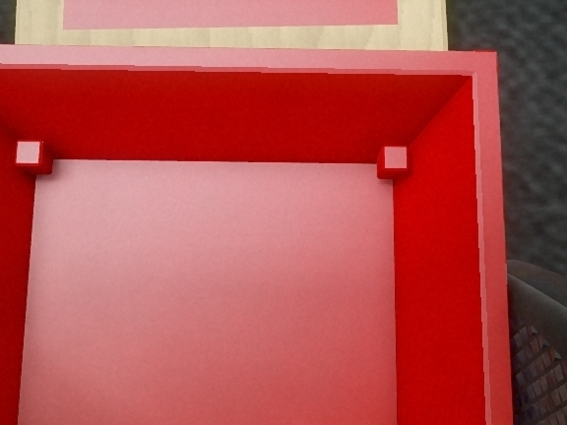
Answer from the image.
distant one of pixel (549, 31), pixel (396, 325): pixel (549, 31)
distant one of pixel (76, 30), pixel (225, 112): pixel (76, 30)
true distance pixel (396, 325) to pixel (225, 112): 3.0 cm
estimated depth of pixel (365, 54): 7.4 cm
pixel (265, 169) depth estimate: 8.5 cm
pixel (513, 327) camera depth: 7.0 cm
